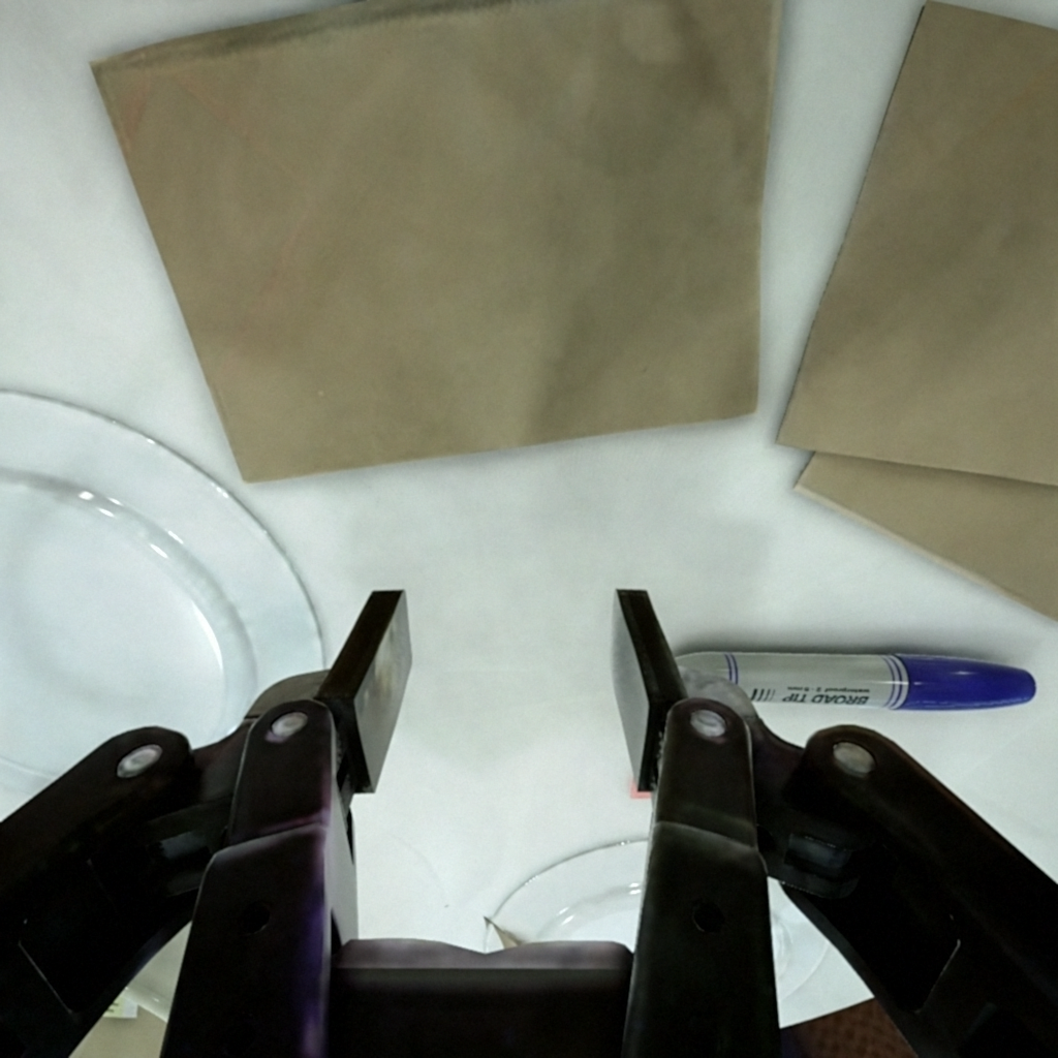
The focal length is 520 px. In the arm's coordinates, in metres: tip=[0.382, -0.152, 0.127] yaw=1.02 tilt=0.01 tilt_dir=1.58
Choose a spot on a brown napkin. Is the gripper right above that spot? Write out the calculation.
Brown napkin: pixel (493, 212)
Where the gripper would land: (514, 520)
Error right in the picture ≈ -0.005 m
Error up in the picture ≈ 0.092 m
Picture right, in the arm's axes = (cos(yaw), sin(yaw)) = (cos(1.02), sin(1.02)) = (0.523, 0.852)
Picture up, in the arm's axes = (-sin(yaw), cos(yaw)) = (-0.852, 0.523)
Move = error right · picture right + error up · picture up = -0.005 · (0.523, 0.852) + 0.092 · (-0.852, 0.523) = (-0.081, 0.044) m
Goal = tip + move = (0.382, -0.152) + (-0.081, 0.044) = (0.301, -0.108) m
Distance to move = √((-0.081)² + 0.044²) = 0.092 m
Lined up (within 0.02 m)? 0.092 ≥ 0.02, so no
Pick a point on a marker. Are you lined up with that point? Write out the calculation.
Marker: pixel (763, 684)
Where the gripper would land: (514, 520)
Error right in the picture ≈ 0.090 m
Error up in the picture ≈ -0.059 m
Picture right, in the arm's axes = (cos(yaw), sin(yaw)) = (cos(1.02), sin(1.02)) = (0.523, 0.852)
Picture up, in the arm's axes = (-sin(yaw), cos(yaw)) = (-0.852, 0.523)
Move = error right · picture right + error up · picture up = 0.090 · (0.523, 0.852) + (-0.059) · (-0.852, 0.523) = (0.097, 0.046) m
Goal = tip + move = (0.382, -0.152) + (0.097, 0.046) = (0.479, -0.106) m
Distance to move = √(0.097² + 0.046²) = 0.107 m
Lined up (within 0.02 m)? 0.107 ≥ 0.02, so no
